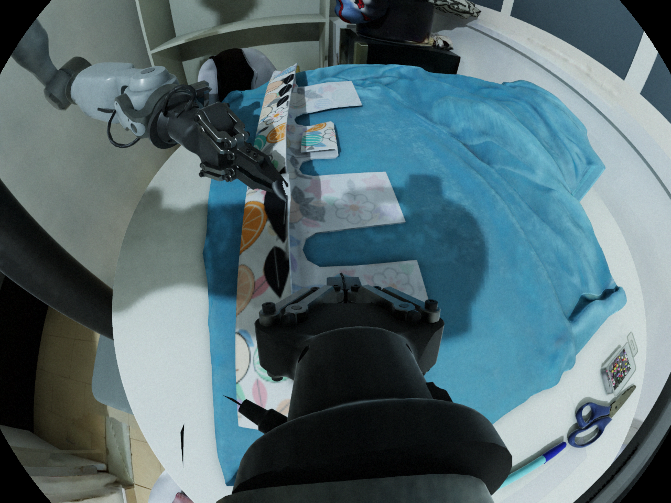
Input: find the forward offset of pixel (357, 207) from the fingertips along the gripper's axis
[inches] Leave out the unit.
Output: 3.9
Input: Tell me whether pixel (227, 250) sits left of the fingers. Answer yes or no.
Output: yes
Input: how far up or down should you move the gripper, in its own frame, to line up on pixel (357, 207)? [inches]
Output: up by 2.2
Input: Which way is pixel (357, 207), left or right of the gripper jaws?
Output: right
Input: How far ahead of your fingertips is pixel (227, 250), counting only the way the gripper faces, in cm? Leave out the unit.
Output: 5.7
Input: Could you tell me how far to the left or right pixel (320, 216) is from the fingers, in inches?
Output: left by 0.8
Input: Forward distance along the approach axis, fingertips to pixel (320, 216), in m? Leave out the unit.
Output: 0.088
